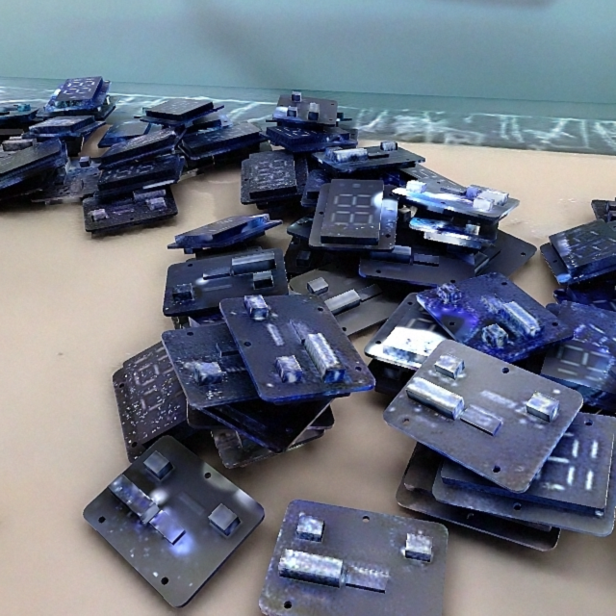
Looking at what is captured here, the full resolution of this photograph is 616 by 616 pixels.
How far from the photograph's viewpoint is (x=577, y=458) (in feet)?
0.543

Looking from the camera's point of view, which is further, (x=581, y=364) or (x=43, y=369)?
(x=43, y=369)

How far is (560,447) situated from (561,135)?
0.259m

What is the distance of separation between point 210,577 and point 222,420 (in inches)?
1.57

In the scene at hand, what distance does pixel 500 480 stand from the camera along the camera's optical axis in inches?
6.39

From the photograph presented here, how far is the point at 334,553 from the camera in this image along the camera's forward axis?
171mm

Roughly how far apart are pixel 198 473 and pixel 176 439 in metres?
0.017

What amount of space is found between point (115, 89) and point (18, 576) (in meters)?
0.381

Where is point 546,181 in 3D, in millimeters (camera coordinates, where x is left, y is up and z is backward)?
(-120, 64, -333)

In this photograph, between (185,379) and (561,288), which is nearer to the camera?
(185,379)

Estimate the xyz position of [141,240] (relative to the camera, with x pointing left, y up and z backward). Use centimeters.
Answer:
(7.8, 3.2, -31.0)

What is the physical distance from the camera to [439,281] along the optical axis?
0.247 metres

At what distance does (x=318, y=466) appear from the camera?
0.201 m

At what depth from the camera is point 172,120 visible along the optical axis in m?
0.357

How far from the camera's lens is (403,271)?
0.250m

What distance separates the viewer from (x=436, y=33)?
55.6 centimetres

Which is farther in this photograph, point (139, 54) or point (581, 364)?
point (139, 54)
